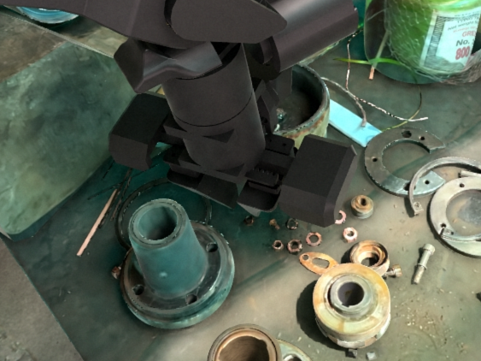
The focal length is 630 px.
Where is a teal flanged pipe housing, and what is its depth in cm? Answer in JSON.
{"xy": [167, 271], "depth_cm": 47.4}
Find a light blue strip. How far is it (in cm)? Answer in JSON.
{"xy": [340, 123], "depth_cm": 63.3}
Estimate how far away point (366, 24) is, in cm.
66.1
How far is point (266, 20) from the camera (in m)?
0.35
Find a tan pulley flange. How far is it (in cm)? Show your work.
Position in the image: (346, 316)
Opposite edges: (351, 263), (351, 347)
Span in the image = 347 - 263 = 84 px
Real span ≈ 6.2 cm
Distance = focal length · real span / span in the image = 630 · 6.2 / 84 = 46.5 cm
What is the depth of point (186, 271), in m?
0.49
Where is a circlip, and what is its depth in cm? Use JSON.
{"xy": [473, 163], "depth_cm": 58.2}
